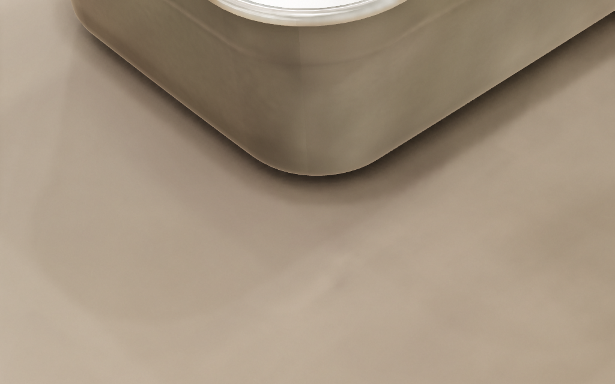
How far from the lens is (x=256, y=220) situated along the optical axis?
0.347 m

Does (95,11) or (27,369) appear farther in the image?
(95,11)

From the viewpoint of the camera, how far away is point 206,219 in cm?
34.8

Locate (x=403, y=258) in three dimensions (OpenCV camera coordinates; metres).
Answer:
(0.022, 0.015, 0.336)

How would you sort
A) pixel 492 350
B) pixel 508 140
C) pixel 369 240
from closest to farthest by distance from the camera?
pixel 492 350 < pixel 369 240 < pixel 508 140

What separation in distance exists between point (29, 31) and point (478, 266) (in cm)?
14.7

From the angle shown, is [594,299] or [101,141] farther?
[101,141]

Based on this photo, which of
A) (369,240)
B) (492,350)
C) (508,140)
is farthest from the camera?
(508,140)

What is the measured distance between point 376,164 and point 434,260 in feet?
0.115

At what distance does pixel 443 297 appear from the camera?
1.074ft

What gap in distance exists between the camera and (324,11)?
1.015ft

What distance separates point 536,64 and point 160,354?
13.2 centimetres

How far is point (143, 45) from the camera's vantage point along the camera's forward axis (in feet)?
1.208

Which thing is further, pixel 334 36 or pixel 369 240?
pixel 369 240

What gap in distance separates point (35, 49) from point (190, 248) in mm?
89

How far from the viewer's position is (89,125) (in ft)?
1.227

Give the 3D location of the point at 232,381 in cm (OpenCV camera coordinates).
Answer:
(-1.6, 4.0, 31.3)

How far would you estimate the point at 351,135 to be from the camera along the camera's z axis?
34.2 cm

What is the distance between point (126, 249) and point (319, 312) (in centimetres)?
4.9

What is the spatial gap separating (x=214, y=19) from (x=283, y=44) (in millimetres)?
19

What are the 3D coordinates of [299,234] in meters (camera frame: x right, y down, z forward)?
(-0.002, 0.010, 0.343)

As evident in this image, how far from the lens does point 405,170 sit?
358mm

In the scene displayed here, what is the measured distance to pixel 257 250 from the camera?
0.340 meters
